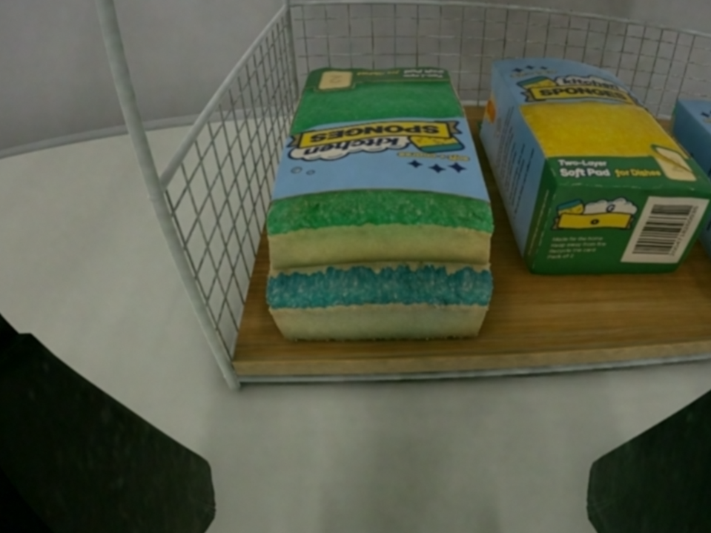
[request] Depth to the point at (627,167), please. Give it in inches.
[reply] 6
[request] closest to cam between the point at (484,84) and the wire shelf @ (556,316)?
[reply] wire shelf @ (556,316)
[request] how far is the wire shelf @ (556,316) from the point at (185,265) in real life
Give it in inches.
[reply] 5
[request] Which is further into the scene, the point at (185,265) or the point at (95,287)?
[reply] point at (95,287)
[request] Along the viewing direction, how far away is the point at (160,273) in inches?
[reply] 9
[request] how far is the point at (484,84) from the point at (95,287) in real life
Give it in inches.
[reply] 12
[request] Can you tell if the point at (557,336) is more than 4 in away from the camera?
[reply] Yes.
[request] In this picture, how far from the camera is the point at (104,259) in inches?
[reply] 9
